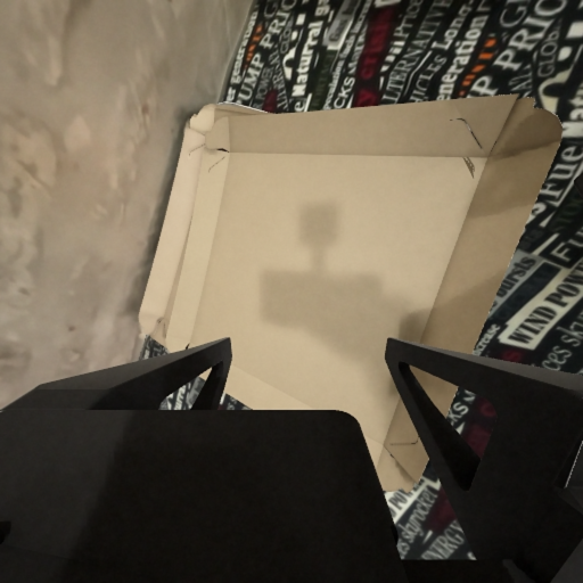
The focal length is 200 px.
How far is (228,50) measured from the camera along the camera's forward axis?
0.358m

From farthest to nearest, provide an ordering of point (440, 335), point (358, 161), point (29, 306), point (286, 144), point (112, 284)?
point (112, 284) → point (29, 306) → point (286, 144) → point (358, 161) → point (440, 335)

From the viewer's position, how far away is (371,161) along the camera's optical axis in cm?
23.8

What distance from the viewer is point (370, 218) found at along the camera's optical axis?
0.241 meters

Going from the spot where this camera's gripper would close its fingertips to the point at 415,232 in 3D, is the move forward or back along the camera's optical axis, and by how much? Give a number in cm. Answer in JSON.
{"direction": "forward", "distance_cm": 10.4}

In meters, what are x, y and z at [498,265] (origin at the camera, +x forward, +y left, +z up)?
(0.180, -0.182, 0.023)

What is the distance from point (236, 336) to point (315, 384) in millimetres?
141

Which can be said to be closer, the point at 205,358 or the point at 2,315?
the point at 205,358

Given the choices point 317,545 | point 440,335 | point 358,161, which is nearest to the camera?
point 317,545

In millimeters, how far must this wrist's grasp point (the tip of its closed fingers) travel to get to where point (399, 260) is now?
172

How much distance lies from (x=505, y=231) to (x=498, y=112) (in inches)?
4.04

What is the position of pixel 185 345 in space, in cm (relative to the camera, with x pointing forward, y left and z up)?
(36.1, 18.8, -9.6)

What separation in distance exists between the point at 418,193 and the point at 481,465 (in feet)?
0.782

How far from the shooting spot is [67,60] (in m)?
0.229

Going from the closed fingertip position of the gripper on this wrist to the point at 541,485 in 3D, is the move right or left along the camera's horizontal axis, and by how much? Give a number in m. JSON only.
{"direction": "right", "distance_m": 0.048}

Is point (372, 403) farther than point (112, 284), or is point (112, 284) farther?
point (112, 284)

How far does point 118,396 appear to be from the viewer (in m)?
0.045

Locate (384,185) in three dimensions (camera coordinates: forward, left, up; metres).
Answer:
(0.234, -0.106, 0.122)

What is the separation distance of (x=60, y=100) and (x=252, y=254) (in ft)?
0.909

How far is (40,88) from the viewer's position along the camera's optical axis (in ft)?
0.733

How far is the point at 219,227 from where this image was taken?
0.337 m

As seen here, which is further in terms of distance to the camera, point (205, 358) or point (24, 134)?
point (24, 134)

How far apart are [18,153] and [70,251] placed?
12.5cm

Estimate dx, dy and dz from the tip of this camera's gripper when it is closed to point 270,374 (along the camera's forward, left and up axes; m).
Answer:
(0.180, 0.041, -0.088)

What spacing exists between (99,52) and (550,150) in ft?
1.567

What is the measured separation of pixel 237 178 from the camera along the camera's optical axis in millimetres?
319

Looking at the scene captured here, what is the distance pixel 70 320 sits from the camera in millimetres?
351
